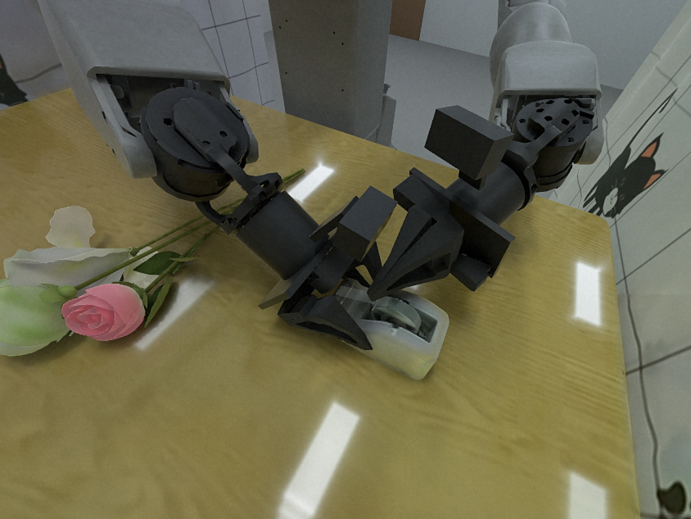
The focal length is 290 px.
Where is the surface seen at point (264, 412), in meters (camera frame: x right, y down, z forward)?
(-0.065, 0.128, 0.250)

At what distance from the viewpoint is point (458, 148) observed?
161 mm

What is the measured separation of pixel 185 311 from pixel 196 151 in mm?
175

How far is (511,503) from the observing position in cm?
20.4

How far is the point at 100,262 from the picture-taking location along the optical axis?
1.001ft

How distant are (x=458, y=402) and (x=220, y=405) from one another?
20.6 centimetres

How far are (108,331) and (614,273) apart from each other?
0.563 m

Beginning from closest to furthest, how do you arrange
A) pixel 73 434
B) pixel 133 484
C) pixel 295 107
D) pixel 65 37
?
pixel 65 37 < pixel 133 484 < pixel 73 434 < pixel 295 107

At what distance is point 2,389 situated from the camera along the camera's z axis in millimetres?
267

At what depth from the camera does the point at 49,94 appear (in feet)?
1.967

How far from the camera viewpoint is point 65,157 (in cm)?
47.3

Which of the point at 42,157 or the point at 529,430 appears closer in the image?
the point at 529,430

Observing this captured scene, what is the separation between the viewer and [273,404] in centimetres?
25.3

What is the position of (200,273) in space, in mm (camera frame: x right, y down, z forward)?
(-159, 16, 340)

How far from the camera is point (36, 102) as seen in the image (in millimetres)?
580

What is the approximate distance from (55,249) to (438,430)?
38.3 cm

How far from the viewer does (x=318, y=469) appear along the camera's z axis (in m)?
0.223

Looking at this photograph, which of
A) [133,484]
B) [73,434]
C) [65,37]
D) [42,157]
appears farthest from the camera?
[42,157]

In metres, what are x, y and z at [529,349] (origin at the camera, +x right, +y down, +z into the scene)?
(0.192, 0.093, 0.277)

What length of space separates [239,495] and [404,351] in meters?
0.158

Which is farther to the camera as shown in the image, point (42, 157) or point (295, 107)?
point (295, 107)

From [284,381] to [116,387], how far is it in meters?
0.139

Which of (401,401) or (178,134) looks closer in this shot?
(178,134)
